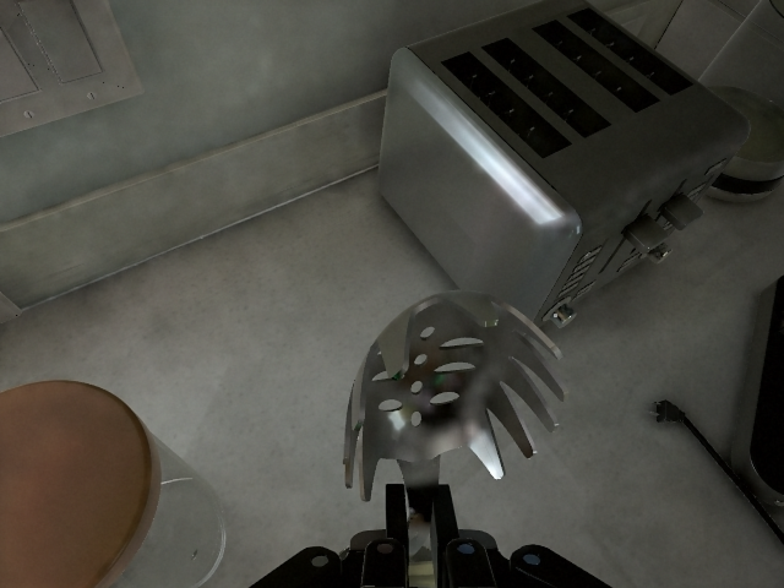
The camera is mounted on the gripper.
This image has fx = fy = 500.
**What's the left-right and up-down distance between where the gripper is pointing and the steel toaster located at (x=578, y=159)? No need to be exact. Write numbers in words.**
right by fourteen centimetres, up by seventeen centimetres

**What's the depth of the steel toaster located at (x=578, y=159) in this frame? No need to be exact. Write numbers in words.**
forty-one centimetres

